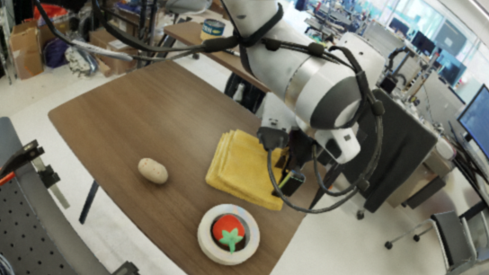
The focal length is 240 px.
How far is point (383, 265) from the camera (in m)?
1.19
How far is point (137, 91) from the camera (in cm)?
62.9
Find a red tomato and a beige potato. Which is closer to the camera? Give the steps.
Red tomato: at (230, 236), depth ≈ 38.0 cm
Beige potato: at (160, 173), depth ≈ 44.2 cm
Compare the depths: 38.0 < 44.2
Closer: red tomato
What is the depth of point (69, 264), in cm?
26.2
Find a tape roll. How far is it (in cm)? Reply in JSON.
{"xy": [254, 235], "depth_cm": 41.1}
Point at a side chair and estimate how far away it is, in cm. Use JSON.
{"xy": [450, 241], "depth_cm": 84.6}
